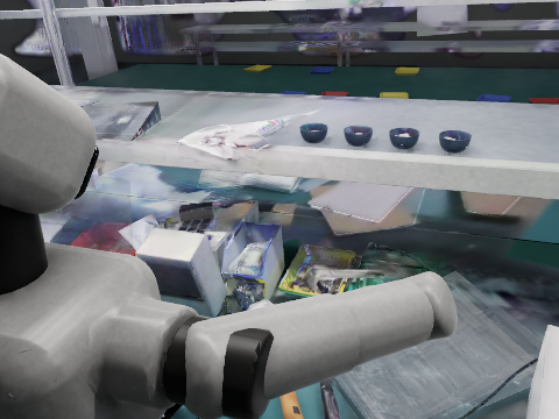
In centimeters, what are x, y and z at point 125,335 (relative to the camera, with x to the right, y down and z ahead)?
(-14.2, 11.7, 42.6)

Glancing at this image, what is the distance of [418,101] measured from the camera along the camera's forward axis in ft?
4.070

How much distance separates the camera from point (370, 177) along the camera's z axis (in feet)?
3.020

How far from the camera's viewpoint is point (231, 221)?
1.323 m

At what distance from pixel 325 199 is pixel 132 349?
1343mm

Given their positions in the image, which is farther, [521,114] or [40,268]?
[521,114]

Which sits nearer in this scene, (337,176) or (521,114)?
(337,176)

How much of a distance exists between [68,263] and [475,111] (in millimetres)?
1016

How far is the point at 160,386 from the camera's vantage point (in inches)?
16.65

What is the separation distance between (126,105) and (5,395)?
96.9 cm

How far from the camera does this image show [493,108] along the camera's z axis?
1.144 meters

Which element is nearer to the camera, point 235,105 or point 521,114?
point 521,114

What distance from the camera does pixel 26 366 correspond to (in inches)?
15.07

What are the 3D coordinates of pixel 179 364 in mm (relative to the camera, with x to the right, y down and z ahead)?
(-88, 139, 409)

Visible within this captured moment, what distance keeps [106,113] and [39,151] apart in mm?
861

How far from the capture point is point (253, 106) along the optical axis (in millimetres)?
1296

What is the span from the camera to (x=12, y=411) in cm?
38.5
